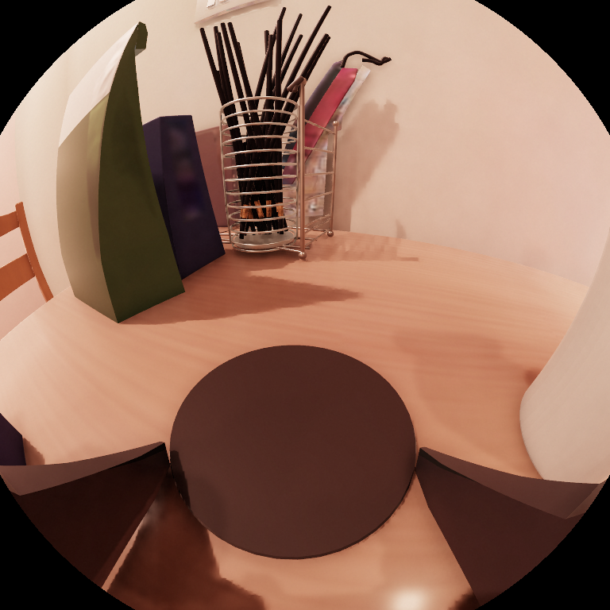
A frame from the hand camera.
depth from camera for the chair at (43, 284)
Roughly 14.3 inches

Tell me the distance from the camera to the coaster at (295, 469).
Roughly 2.6 inches

Say the depth of the point at (140, 305).
Roughly 5.7 inches

Depth estimate for the red packet at (325, 105), please.
Roughly 8.5 inches

Out of the point at (457, 322) and the point at (529, 221), which one is the farther away?
The point at (529, 221)

